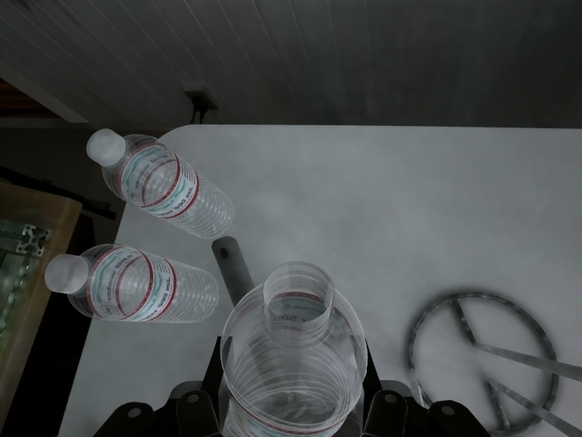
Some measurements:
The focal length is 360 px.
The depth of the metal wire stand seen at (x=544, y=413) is 19.6 cm.
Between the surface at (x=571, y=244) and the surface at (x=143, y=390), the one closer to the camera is the surface at (x=571, y=244).
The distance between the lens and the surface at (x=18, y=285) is 47.4 cm.
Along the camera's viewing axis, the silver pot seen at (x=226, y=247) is 32.1 cm out.
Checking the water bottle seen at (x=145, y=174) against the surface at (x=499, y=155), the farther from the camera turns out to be the surface at (x=499, y=155).
